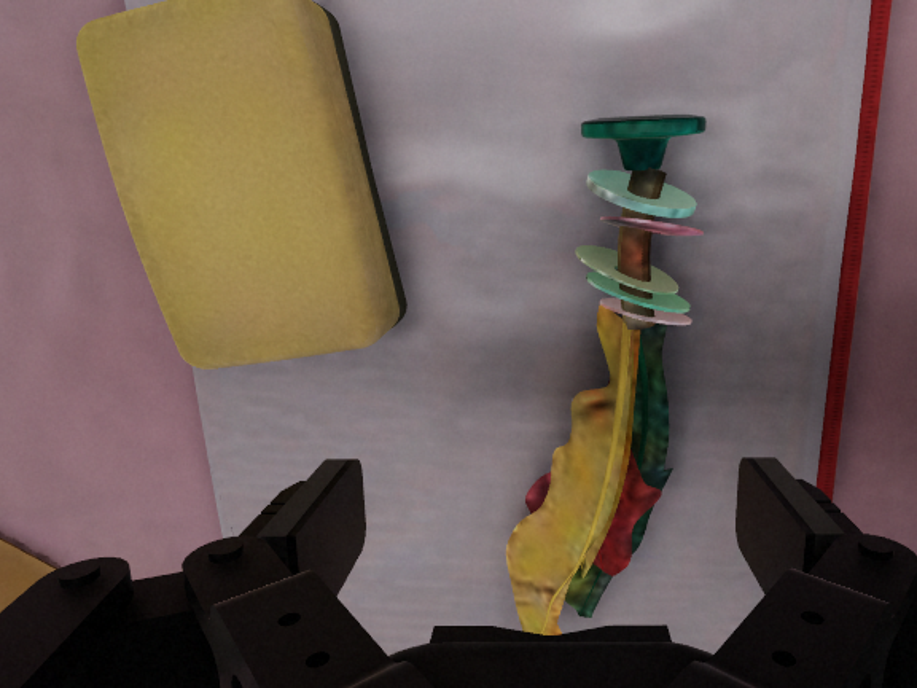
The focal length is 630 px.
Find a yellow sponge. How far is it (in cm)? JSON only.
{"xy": [268, 215], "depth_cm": 19.3}
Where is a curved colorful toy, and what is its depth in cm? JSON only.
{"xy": [600, 470], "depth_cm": 21.6}
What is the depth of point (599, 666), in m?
0.075
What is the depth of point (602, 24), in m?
0.203
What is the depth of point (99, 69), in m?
0.183
